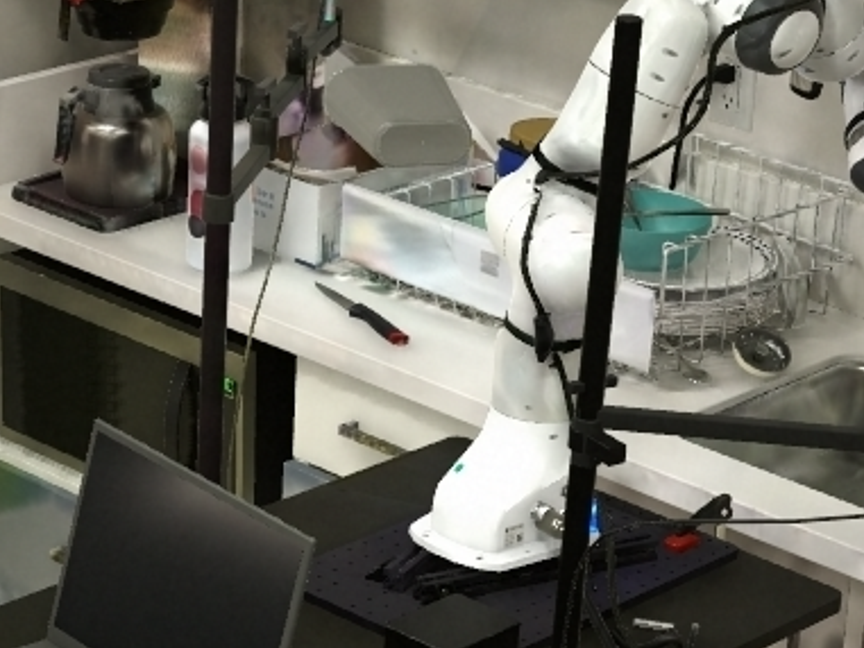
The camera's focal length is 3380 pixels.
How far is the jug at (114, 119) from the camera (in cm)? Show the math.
Physical span ≈ 21.0 cm
Edges: (114, 63), (114, 207)
Span in the image = 207 - 63 = 144 px
Distance = focal length × physical span / span in the image = 3380 × 21.0 / 144 = 492.9 cm
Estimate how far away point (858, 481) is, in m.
4.436
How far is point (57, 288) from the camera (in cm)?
485.2
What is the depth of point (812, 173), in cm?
457.9
